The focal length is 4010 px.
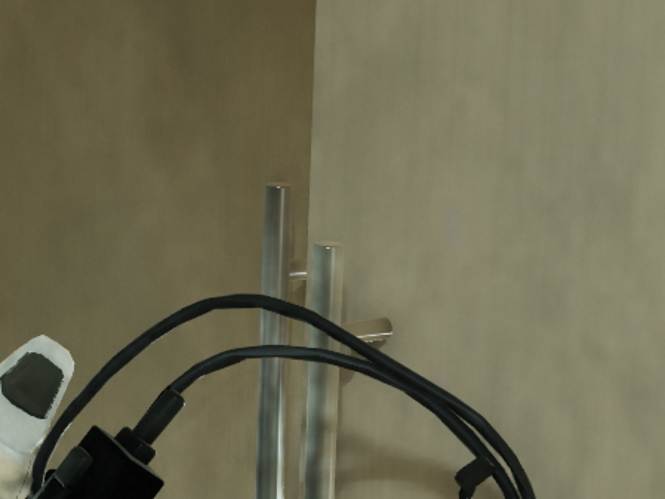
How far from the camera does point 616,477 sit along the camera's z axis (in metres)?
1.492

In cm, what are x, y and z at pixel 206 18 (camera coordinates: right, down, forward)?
(-5.6, -10.2, 176.7)

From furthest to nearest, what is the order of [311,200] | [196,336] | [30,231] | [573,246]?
[30,231]
[196,336]
[311,200]
[573,246]

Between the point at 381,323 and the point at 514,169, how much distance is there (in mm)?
99

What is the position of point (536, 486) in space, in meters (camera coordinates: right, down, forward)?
(0.078, 0.090, 1.526)

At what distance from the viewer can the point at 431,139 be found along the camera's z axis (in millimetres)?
1555

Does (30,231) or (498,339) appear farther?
(30,231)

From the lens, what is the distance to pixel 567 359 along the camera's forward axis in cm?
150.6

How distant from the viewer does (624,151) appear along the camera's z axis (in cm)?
147.3

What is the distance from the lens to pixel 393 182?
5.167 feet

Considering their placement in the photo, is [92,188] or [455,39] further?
[92,188]

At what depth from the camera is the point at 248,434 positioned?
1.760 m

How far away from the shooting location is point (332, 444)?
1571 mm

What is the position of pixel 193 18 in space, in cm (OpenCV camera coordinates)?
(-6.2, -10.2, 177.6)

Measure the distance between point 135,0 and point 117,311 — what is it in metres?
0.145

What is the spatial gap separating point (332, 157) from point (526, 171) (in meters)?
0.114

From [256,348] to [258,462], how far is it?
0.190 meters

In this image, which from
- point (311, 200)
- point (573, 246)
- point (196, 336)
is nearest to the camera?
point (573, 246)

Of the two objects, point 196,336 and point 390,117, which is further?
point 196,336

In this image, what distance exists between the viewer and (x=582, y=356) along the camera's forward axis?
4.921ft

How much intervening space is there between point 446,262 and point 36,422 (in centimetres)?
17.6

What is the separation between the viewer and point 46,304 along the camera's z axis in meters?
1.900

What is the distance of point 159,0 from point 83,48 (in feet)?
0.234
